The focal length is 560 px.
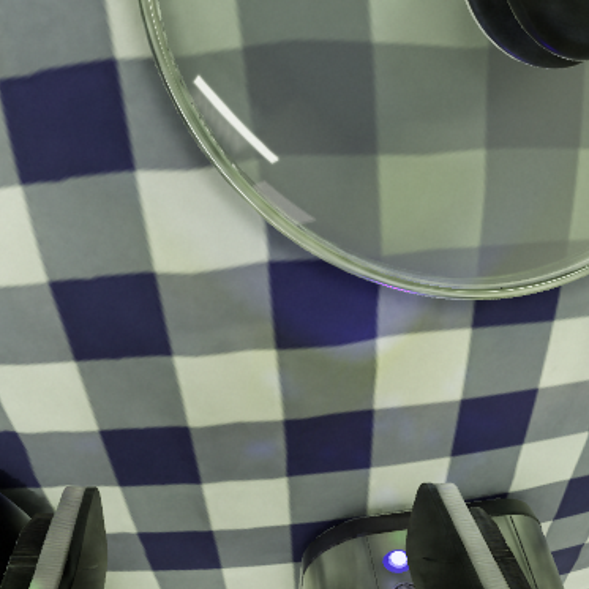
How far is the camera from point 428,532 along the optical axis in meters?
0.10

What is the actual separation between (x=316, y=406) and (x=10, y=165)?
16.6cm

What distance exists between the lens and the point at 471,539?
0.09 metres

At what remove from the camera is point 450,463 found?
0.28 m

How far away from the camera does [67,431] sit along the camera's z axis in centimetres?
24.5

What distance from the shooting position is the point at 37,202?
0.19 m

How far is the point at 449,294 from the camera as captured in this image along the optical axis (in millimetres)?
216

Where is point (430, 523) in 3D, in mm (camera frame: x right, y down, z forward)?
(27, 42, 98)

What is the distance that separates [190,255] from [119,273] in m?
0.03

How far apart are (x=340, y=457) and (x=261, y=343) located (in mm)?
80

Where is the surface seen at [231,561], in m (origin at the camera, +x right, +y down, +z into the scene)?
(-0.035, 0.158, 0.306)

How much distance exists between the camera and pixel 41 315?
21.4cm

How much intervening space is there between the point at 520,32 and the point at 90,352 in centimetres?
20.1

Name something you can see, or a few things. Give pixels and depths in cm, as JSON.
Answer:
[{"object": "clear glass pot lid", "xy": [444, 97], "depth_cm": 16.2}]

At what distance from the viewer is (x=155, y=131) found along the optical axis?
18.5cm
